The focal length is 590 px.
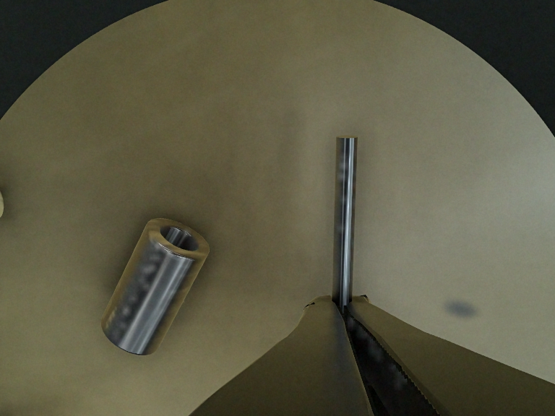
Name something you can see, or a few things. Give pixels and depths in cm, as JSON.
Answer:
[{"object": "short silver hollow cylinder", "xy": [154, 310], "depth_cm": 11.2}, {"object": "thin silver rod", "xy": [340, 250], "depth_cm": 10.5}]

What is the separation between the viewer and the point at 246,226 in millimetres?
121

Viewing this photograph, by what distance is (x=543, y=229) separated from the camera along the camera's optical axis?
4.77 inches

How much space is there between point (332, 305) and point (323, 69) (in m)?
0.043

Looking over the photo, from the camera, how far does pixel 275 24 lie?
107mm

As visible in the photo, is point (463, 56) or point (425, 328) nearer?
point (463, 56)

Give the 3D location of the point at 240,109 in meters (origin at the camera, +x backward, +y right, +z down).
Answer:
(-0.112, -0.007, -0.019)

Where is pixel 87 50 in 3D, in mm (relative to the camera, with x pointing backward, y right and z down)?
(-109, -35, -29)

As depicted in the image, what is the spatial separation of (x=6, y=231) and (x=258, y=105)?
2.29 inches

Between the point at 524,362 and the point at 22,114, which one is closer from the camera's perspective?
the point at 22,114

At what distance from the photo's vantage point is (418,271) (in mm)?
125

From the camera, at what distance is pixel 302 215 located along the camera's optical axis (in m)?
0.120

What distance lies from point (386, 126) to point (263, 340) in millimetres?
54

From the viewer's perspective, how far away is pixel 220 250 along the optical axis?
0.123 meters

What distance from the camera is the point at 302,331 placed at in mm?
83

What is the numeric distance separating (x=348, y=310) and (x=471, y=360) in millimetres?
36

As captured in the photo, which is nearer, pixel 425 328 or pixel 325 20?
pixel 325 20

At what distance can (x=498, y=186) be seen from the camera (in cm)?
11.8
